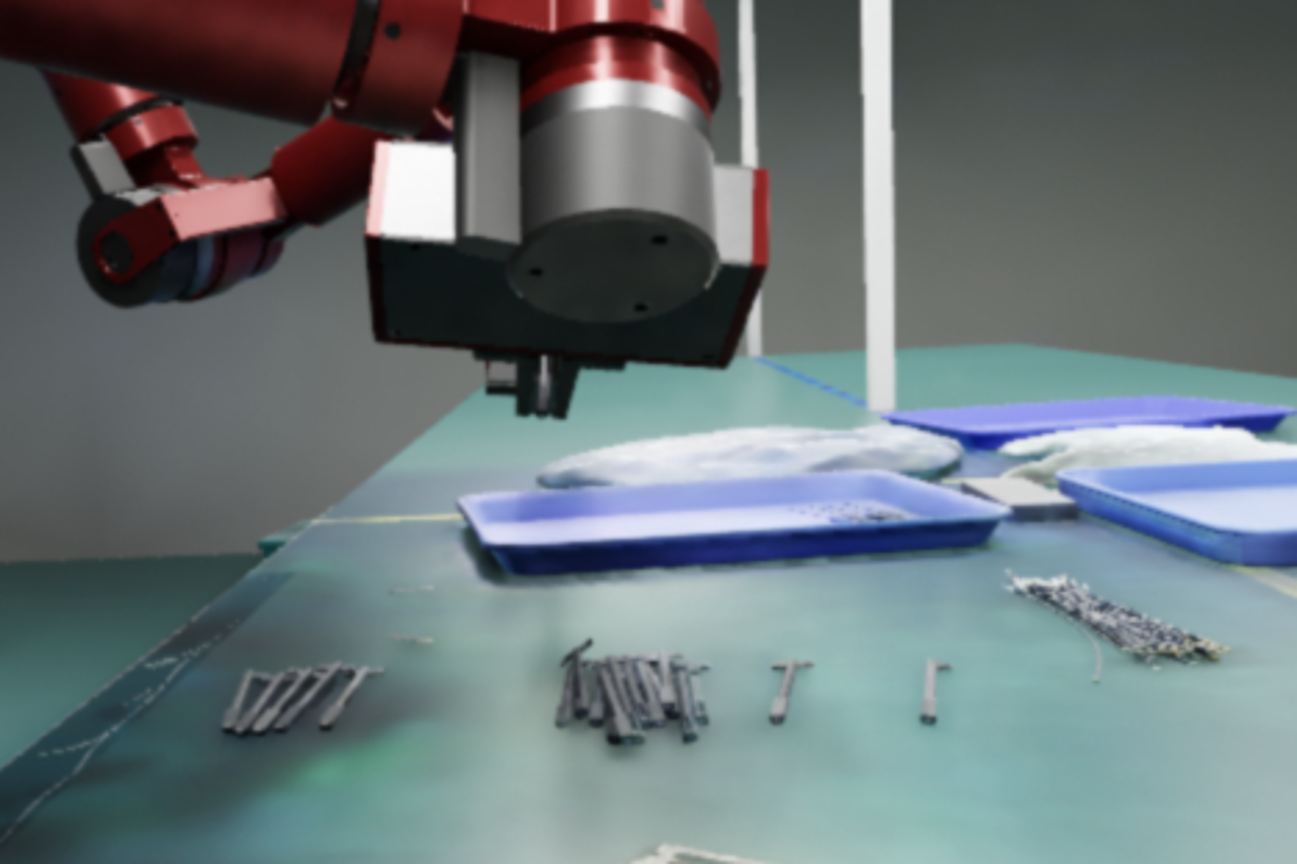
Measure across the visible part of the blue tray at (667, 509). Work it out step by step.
Actual size ≈ 35.6 cm
Opposite edges: (477, 537), (999, 504)
Size in pixels = √((999 - 477)² + (537 - 504)²) = 523 px
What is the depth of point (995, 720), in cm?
58.5
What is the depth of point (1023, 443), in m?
1.384
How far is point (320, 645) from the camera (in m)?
0.778
